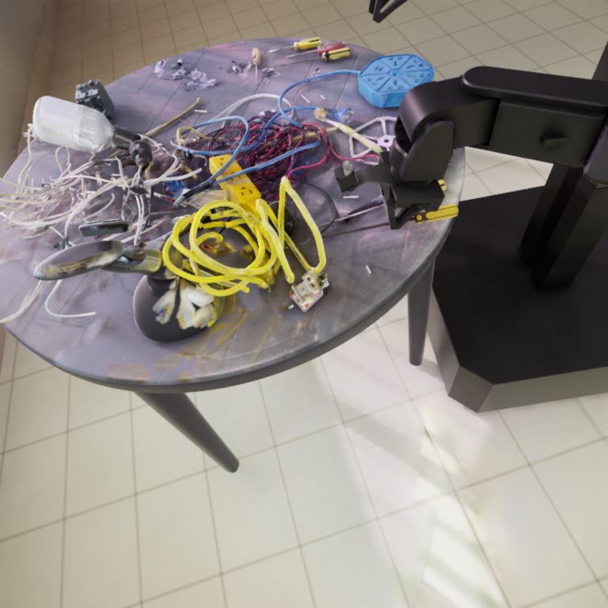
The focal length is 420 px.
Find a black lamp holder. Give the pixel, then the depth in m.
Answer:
(142, 155), 0.789 m

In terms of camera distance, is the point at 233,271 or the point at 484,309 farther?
the point at 484,309

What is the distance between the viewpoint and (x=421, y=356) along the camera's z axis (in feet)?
4.082

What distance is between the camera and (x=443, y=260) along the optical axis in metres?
1.212

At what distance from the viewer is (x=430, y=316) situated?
1249 millimetres

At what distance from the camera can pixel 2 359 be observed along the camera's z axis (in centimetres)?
155.5

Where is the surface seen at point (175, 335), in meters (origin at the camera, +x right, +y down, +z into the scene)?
(-0.184, 0.045, 0.600)

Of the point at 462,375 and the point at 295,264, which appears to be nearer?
the point at 295,264

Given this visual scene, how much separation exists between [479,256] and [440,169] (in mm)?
755

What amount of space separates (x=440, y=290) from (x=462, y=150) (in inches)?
19.09

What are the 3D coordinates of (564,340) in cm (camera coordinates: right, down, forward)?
(63.8, 9.0, 102.8)

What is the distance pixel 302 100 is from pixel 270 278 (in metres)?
0.494

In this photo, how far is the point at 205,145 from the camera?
869mm

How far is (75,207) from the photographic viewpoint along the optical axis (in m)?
0.757

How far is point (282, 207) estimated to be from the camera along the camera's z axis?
0.636m

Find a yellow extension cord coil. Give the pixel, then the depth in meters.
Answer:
(207, 213), 0.651 meters

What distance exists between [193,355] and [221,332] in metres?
0.050

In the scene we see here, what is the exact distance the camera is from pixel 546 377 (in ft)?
3.262
